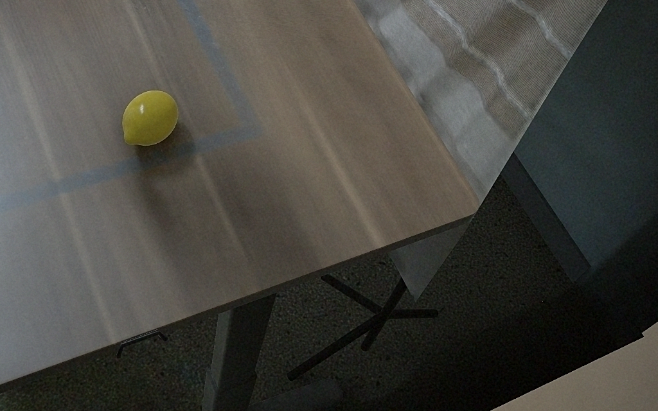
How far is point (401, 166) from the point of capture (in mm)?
1034

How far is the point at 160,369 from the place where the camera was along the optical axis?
1.696 m

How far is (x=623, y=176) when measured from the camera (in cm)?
174.1

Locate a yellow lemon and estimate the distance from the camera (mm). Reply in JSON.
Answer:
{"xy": [138, 117], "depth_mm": 930}

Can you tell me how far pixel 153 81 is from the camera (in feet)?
3.391

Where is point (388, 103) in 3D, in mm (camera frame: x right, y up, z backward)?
(85, 147, -1088)

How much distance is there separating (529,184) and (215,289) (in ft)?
4.426

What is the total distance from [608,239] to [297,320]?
2.565 ft

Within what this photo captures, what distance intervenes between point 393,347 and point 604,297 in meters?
0.565

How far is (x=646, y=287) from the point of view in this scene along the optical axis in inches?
70.06

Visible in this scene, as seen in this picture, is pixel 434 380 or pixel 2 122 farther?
pixel 434 380

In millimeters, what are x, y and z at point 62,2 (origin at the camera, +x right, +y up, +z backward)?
(-379, 289, -1077)

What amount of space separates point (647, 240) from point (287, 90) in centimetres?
105.9

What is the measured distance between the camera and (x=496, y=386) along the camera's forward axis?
181.7cm

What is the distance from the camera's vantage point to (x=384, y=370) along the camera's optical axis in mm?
1788

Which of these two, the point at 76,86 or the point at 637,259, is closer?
the point at 76,86

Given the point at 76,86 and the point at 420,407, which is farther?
the point at 420,407

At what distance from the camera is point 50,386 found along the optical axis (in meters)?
1.635
